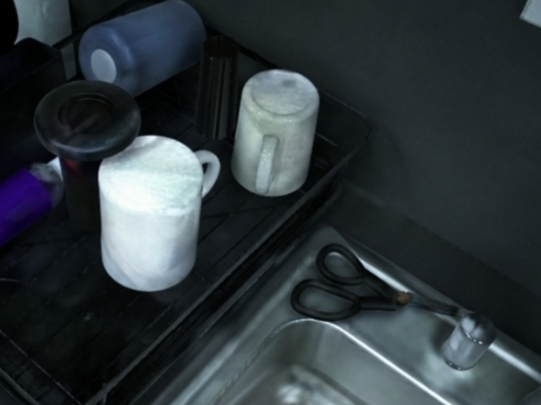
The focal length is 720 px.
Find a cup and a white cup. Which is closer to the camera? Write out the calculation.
Cup: at (286, 124), depth ~ 64.5 cm
White cup: at (140, 186), depth ~ 56.8 cm
Compare the depths: 56.8 < 64.5
Closer to the camera: white cup
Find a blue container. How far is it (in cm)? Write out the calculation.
Location: (166, 51)
Edges: (82, 72), (205, 30)
Span in the image = sqrt((205 - 82)**2 + (72 - 30)**2) = 130 px
Actual span ~ 13.6 cm
Distance = focal length * actual span / span in the image = 720 * 13.6 / 130 = 75.3 cm
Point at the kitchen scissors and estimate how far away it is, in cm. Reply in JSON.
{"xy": [382, 303], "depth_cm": 68.0}
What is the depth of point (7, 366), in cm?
61.5
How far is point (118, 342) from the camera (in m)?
0.639
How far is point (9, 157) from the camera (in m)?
0.669
